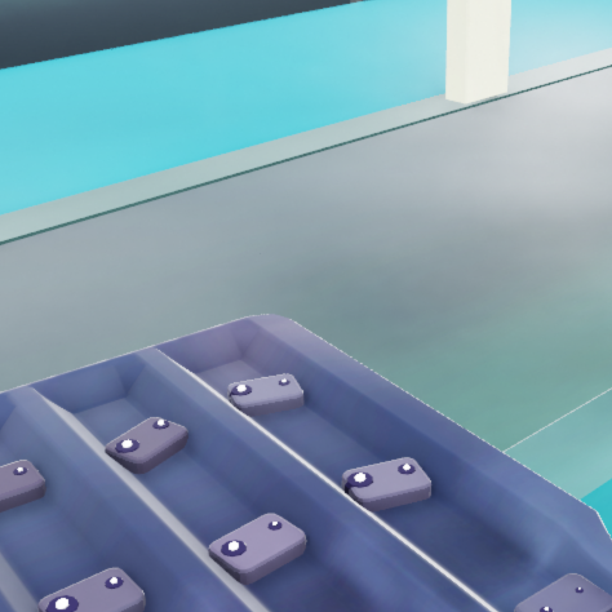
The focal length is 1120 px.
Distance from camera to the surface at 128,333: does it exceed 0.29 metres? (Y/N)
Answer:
Y
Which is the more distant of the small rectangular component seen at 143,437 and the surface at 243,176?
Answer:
The surface at 243,176 lies farther out.
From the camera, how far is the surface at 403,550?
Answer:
I'd say 0.223 metres.
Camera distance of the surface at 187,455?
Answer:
Around 0.273 metres.
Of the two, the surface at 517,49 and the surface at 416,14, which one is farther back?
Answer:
That would be the surface at 416,14.
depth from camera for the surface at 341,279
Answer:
0.682 metres from the camera.
